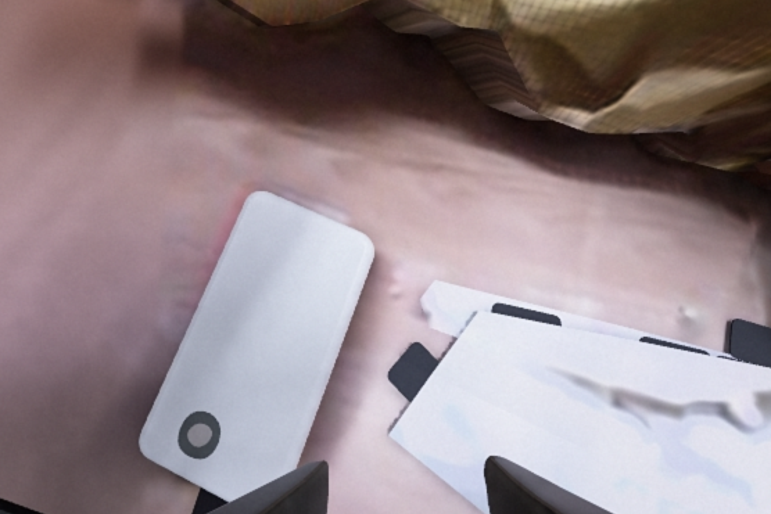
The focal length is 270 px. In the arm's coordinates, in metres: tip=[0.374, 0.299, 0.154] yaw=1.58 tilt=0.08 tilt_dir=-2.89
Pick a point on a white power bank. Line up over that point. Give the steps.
White power bank: at (260, 403)
Where the gripper would land: (407, 379)
Offset right in the picture ~ -0.075 m
Offset up in the picture ~ -0.007 m
Picture right, in the arm's axes = (cos(yaw), sin(yaw)) = (cos(1.58), sin(1.58)) = (-0.009, 1.000)
Picture up, in the arm's axes = (-sin(yaw), cos(yaw)) = (-1.000, -0.009)
Move = offset right * picture right + offset up * picture up = -0.075 * (-0.009, 1.000) + (-0.007) * (-1.000, -0.009) = (0.008, -0.075) m
New position = tip + move = (0.374, 0.299) + (0.008, -0.075) = (0.382, 0.224) m
Length of the move = sqrt(0.008**2 + (-0.075)**2) = 0.075 m
Lined up before moving (within 0.02 m)? 0.075 >= 0.02, so no
